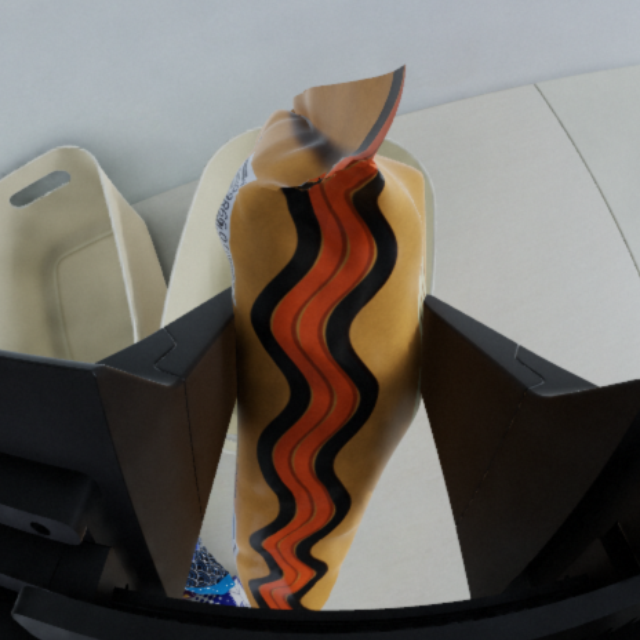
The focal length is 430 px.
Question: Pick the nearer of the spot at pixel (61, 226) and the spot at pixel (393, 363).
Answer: the spot at pixel (393, 363)

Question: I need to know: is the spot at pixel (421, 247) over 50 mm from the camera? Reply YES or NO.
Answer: YES

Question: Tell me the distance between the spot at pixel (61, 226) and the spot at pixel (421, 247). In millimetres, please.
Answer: 491 mm

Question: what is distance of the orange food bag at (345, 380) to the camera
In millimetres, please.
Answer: 75 mm

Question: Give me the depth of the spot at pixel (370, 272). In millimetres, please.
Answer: 68 mm

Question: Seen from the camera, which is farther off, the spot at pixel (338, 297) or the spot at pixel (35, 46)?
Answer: the spot at pixel (35, 46)

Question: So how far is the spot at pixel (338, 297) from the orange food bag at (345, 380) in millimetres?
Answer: 15 mm

